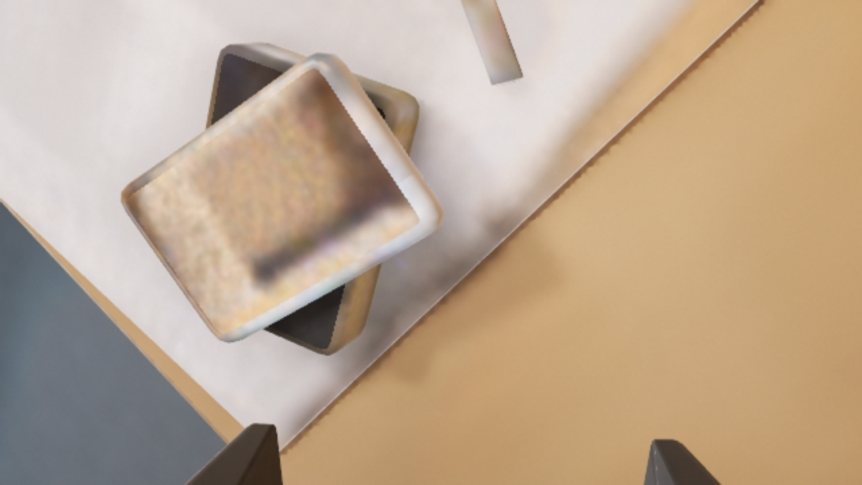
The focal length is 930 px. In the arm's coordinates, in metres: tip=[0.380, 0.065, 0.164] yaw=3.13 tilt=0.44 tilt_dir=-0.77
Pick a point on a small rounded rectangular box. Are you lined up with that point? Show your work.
Small rounded rectangular box: pixel (271, 233)
Spot straight below the gripper: (657, 209)
Gap right in the image ≈ -0.100 m
Gap up in the image ≈ -0.010 m
Image right, in the arm's axes = (cos(yaw), sin(yaw)) = (cos(3.13), sin(3.13)) = (-1.000, 0.012)
Image up, in the arm's axes = (-sin(yaw), cos(yaw)) = (-0.012, -1.000)
Move = gap right * image right + gap up * image up = -0.100 * (-1.000, 0.012) + (-0.010) * (-0.012, -1.000) = (0.100, 0.009) m
Goal = tip + move = (0.380, 0.065) + (0.100, 0.009) = (0.480, 0.074) m
Length of the move = sqrt(0.100^2 + 0.009^2) = 0.100 m
Lined up (within 0.02 m)? 0.100 >= 0.02, so no
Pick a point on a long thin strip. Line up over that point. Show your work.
Long thin strip: pixel (496, 68)
Spot straight below the gripper: (657, 209)
Gap right in the image ≈ -0.045 m
Gap up in the image ≈ 0.035 m
Image right, in the arm's axes = (cos(yaw), sin(yaw)) = (cos(3.13), sin(3.13)) = (-1.000, 0.012)
Image up, in the arm's axes = (-sin(yaw), cos(yaw)) = (-0.012, -1.000)
Move = gap right * image right + gap up * image up = -0.045 * (-1.000, 0.012) + 0.035 * (-0.012, -1.000) = (0.045, -0.036) m
Goal = tip + move = (0.380, 0.065) + (0.045, -0.036) = (0.425, 0.029) m
Length of the move = sqrt(0.045^2 + (-0.036)^2) = 0.058 m
Lined up to begin with (within 0.02 m)? 0.058 >= 0.02, so no
